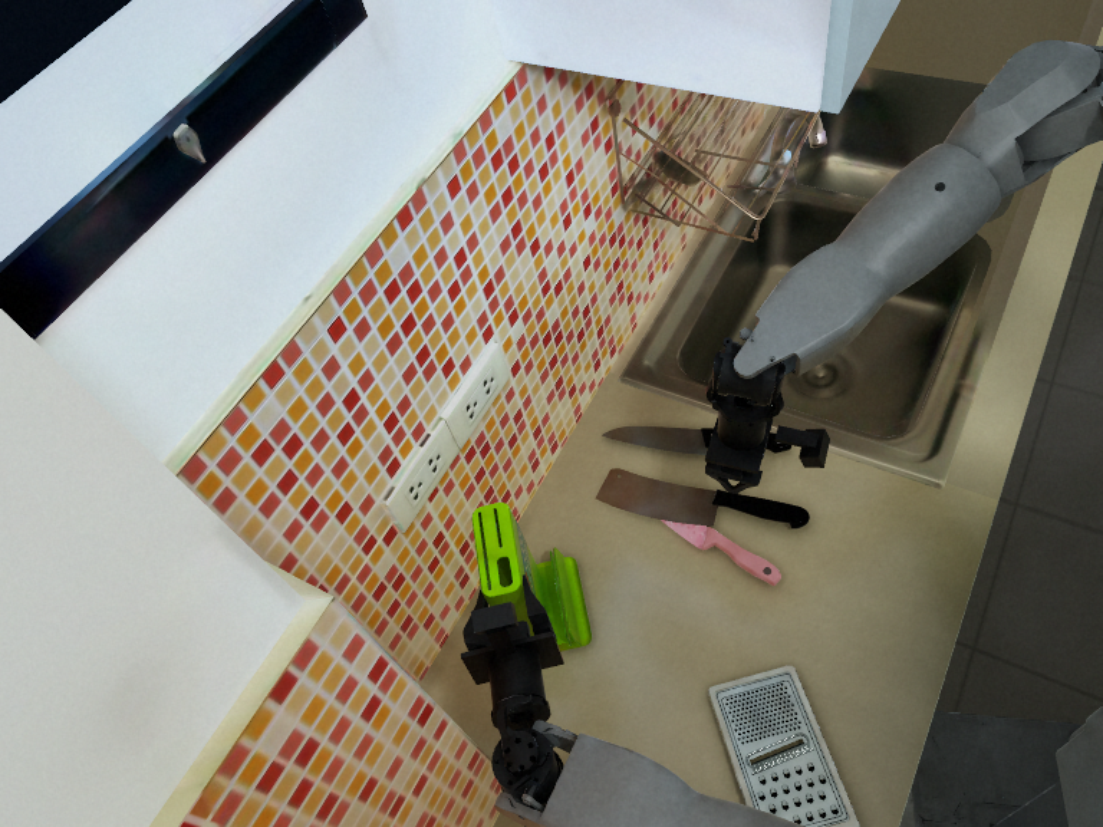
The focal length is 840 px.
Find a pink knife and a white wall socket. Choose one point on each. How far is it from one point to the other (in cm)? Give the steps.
Pink knife: pixel (753, 562), depth ≈ 112.9 cm
White wall socket: pixel (431, 454), depth ≈ 95.4 cm
Offset in the image plane ≈ 43.4 cm
Depth offset = 112.9 - 95.4 = 17.5 cm
Distance = √(offset in the image plane² + depth offset²) = √(43.4² + 17.5²) = 46.8 cm
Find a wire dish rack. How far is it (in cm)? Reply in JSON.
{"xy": [671, 165], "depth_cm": 124.0}
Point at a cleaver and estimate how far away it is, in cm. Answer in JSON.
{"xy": [632, 493], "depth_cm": 123.7}
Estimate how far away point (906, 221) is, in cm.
87.8
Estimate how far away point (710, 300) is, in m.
1.462
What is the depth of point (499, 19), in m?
0.837
